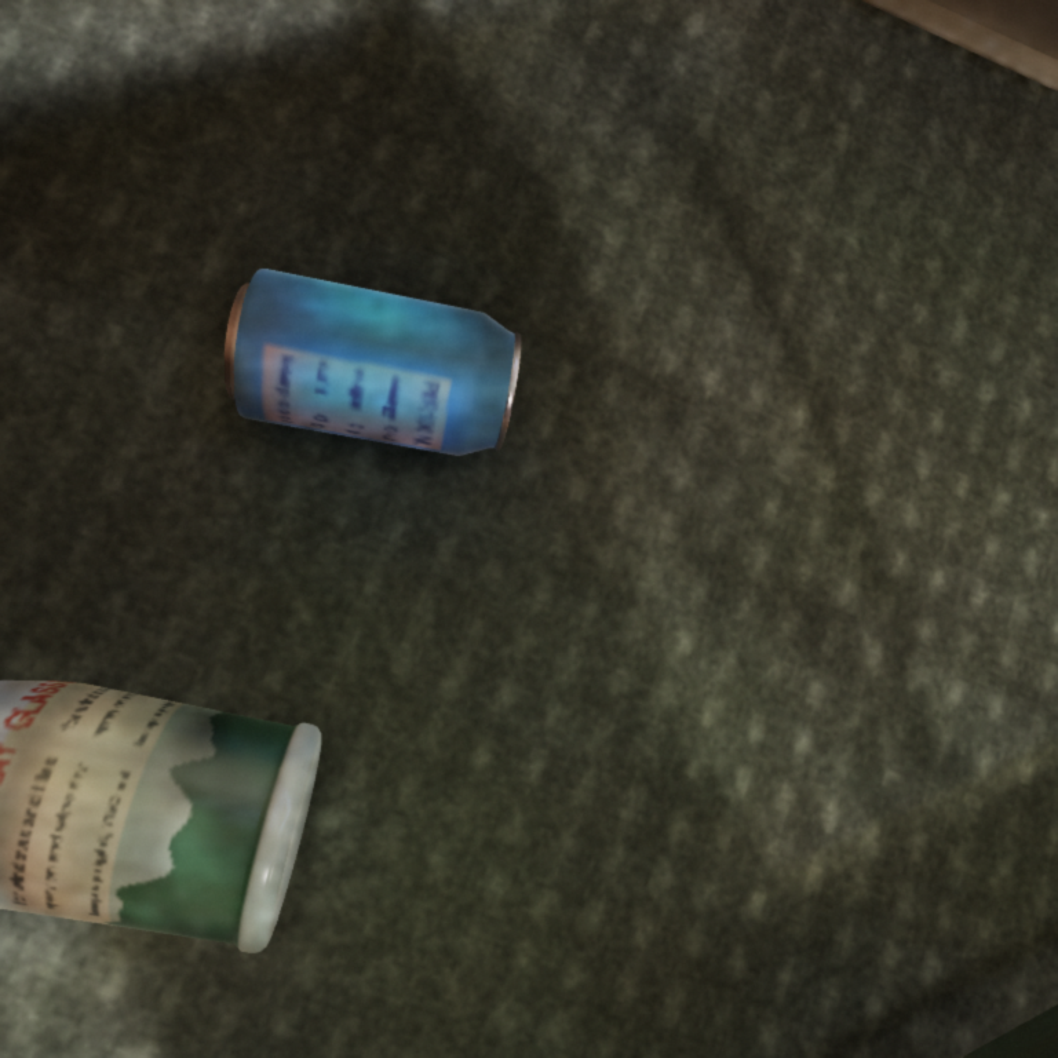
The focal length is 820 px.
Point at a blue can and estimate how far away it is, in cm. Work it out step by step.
Pixel: (313, 358)
Endpoints: (226, 337), (515, 395)
Size in pixels = √((515 − 226)² + (395 − 337)²) = 295 px
Real size ≈ 12.1 cm
Depth = focal length × real size / size in pixels = 820 × 12.1 / 295 = 33.6 cm
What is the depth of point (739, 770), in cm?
41.2
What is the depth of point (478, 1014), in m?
0.38
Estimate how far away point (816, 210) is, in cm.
45.6
